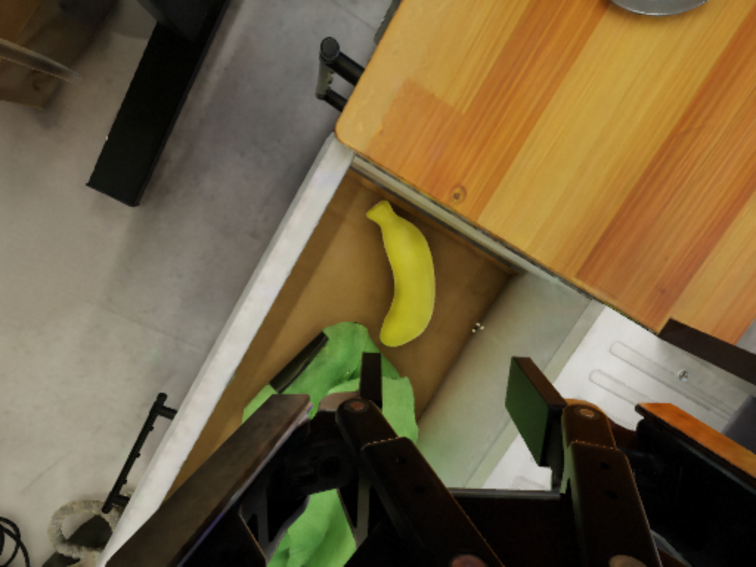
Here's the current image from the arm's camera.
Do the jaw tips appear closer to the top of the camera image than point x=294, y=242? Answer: No.
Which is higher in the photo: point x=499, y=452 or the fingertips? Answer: The fingertips.
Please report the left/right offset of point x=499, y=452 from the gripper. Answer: Right by 1.7 inches.
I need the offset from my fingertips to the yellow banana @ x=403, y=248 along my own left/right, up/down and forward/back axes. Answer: Left by 0.3 inches, up by 1.2 inches, forward by 4.0 inches.
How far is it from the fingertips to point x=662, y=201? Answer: About 5.7 inches.
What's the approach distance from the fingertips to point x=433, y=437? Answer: About 4.7 inches.
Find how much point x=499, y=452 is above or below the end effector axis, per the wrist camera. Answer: Down by 3.0 inches.
